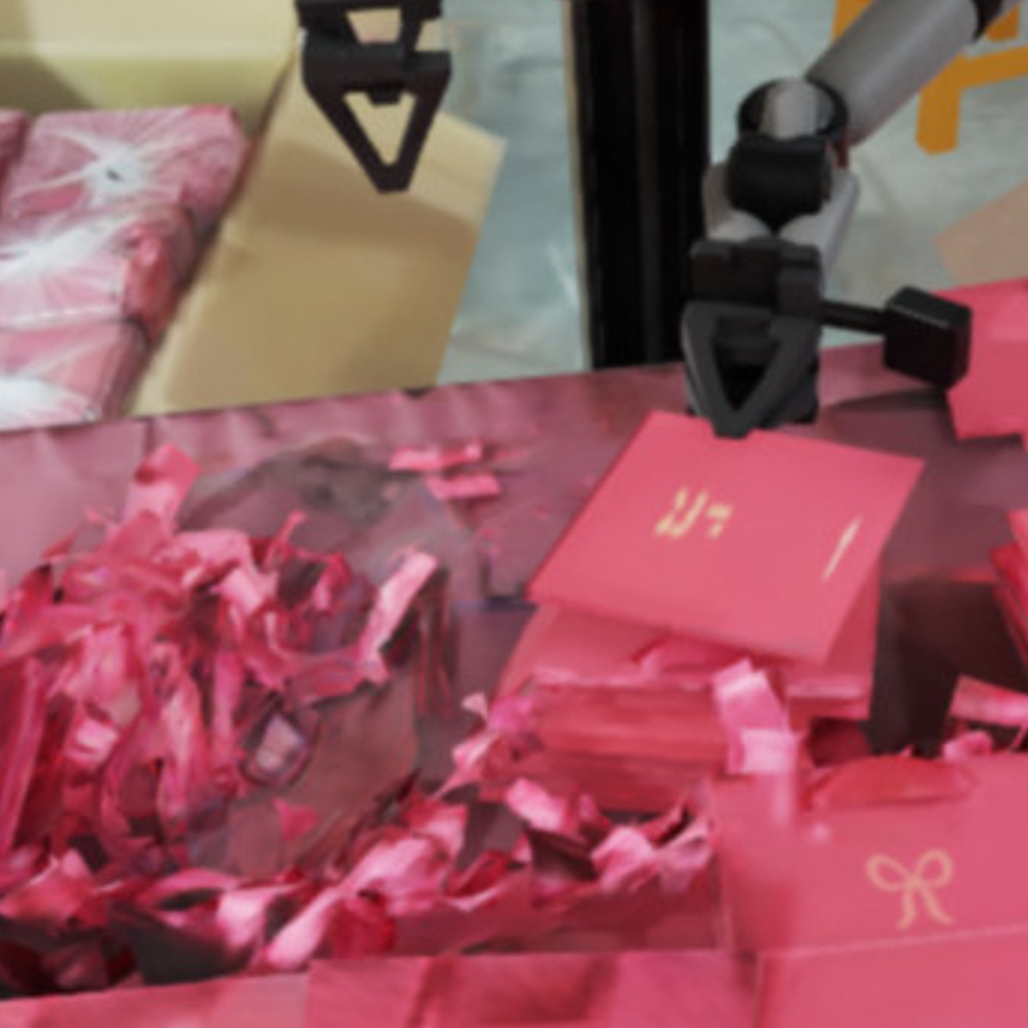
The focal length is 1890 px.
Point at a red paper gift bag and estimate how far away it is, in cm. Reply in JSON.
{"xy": [638, 539], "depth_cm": 83.9}
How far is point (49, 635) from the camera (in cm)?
86.9
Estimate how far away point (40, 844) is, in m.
0.700
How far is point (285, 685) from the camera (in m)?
0.865
